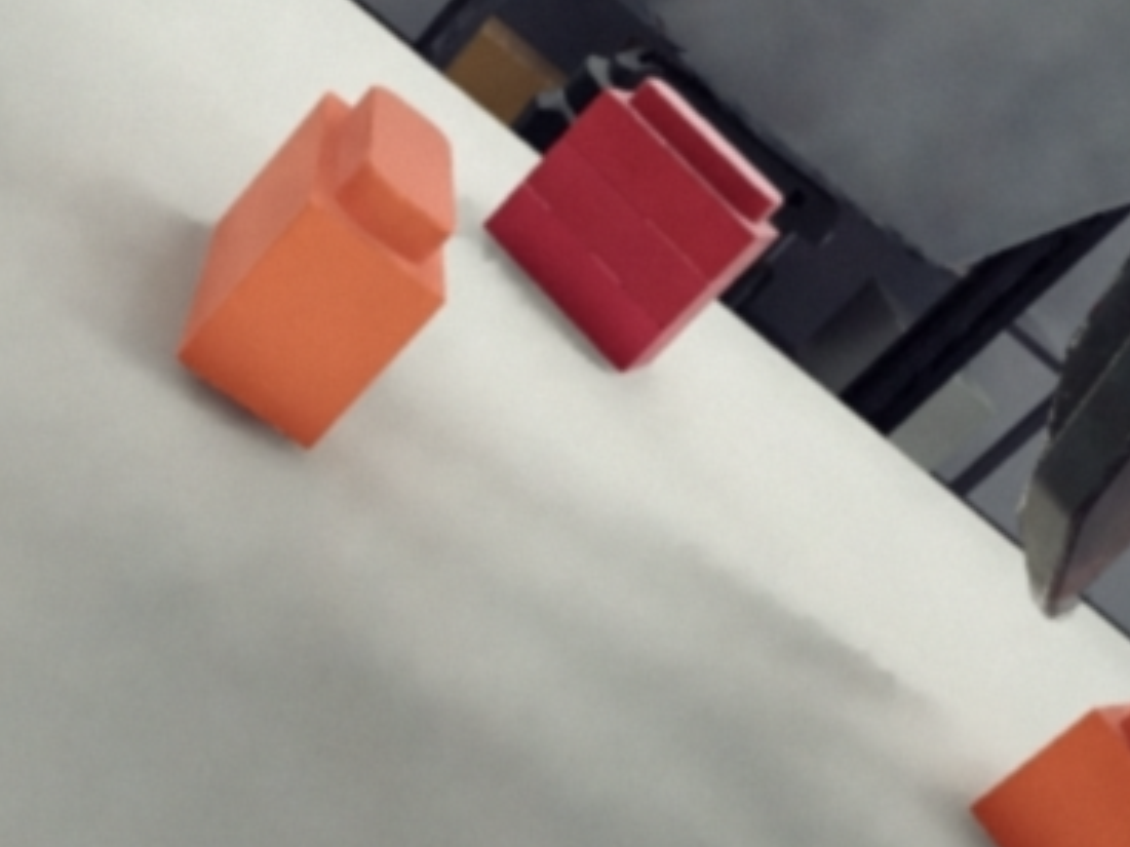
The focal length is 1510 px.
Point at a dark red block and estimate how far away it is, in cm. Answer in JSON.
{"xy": [638, 174], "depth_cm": 22.0}
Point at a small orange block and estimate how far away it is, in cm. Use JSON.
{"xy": [300, 352], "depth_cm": 13.7}
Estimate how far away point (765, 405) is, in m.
0.265
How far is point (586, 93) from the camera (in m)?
0.455
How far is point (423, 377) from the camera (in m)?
0.173
